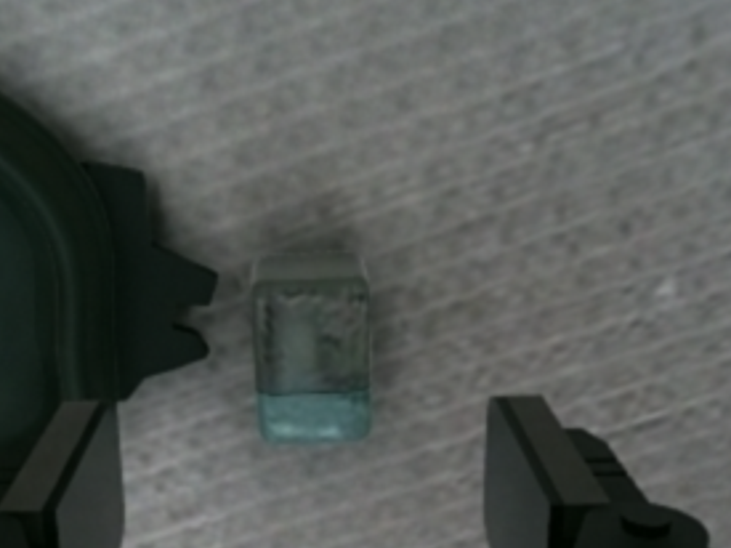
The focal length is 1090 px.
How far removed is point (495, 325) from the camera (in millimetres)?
239

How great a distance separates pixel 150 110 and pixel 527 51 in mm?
76

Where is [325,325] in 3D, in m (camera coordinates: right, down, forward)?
(-0.008, 0.010, 0.211)

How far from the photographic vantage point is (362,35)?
220mm

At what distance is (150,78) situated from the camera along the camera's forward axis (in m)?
0.22

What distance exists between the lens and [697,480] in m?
0.25

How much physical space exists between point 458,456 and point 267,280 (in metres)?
0.07

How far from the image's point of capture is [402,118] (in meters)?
0.23

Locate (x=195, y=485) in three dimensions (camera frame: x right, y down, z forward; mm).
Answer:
(-39, 49, 245)

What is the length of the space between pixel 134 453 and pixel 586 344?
104 millimetres

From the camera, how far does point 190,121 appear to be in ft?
0.73

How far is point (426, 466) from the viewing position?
0.813 ft

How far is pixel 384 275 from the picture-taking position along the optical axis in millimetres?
234

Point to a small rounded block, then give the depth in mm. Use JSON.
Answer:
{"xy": [285, 424], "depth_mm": 216}

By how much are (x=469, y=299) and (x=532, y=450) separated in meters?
0.11
